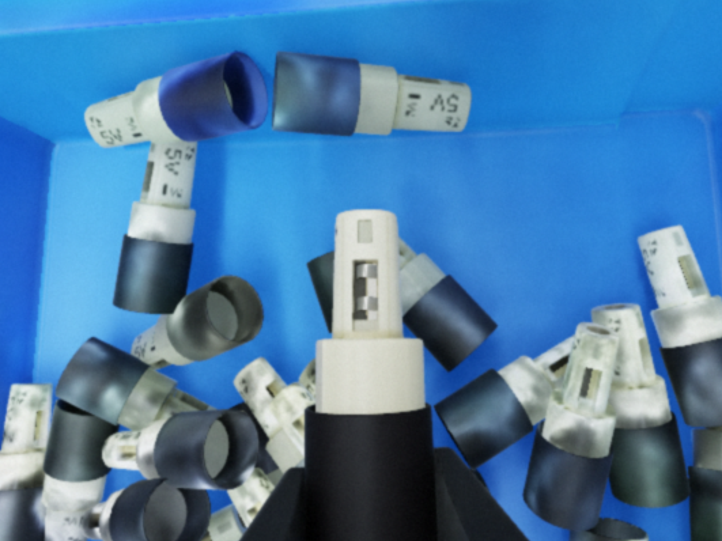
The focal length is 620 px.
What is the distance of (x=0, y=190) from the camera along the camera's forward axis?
222mm

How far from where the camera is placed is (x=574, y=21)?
0.154m

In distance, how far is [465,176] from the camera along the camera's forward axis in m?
0.217

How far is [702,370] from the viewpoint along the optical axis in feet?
0.575

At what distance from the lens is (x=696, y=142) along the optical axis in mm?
204

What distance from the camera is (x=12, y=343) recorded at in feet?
0.757

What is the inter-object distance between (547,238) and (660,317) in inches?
1.72

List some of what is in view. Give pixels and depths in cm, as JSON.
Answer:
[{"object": "cream plastic component", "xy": [363, 321], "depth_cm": 10.9}, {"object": "black cylinder", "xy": [348, 469], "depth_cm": 10.0}]

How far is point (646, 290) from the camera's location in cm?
20.5

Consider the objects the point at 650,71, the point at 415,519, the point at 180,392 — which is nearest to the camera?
the point at 415,519

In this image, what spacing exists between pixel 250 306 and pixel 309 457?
10.5cm

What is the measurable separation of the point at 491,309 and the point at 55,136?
7.12 inches

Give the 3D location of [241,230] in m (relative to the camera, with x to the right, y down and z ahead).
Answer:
(-0.044, -0.016, 0.230)

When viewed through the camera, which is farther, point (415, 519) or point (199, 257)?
point (199, 257)

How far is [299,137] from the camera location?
22.6 centimetres

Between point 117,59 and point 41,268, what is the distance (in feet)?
0.334

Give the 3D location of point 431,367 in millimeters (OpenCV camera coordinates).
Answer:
(24, 32, 215)
